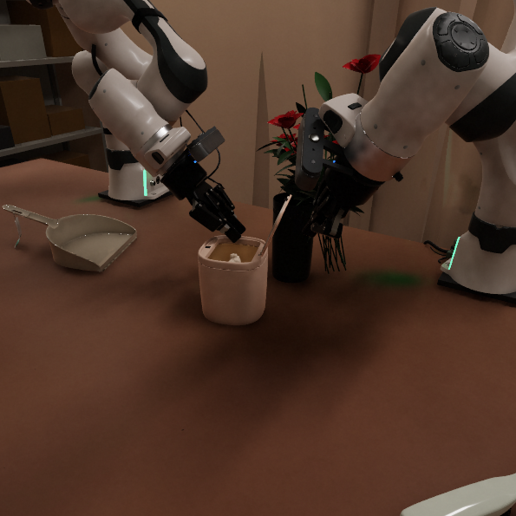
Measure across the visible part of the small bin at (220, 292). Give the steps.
Physical size ≈ 12.8 cm
Opposite edges: (202, 246), (267, 262)
Size in the image = √((267 - 202)² + (262 - 246)²) = 67 px
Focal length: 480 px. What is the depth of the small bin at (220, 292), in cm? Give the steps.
Distance from the camera = focal length · physical size / size in the image = 480 · 12.8 / 67 = 91.7 cm
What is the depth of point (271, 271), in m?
1.114
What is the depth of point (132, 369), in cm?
79.5
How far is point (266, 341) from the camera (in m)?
0.872
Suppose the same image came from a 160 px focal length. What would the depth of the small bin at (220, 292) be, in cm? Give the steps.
Distance from the camera = focal length · physical size / size in the image = 160 · 12.8 / 67 = 30.6 cm
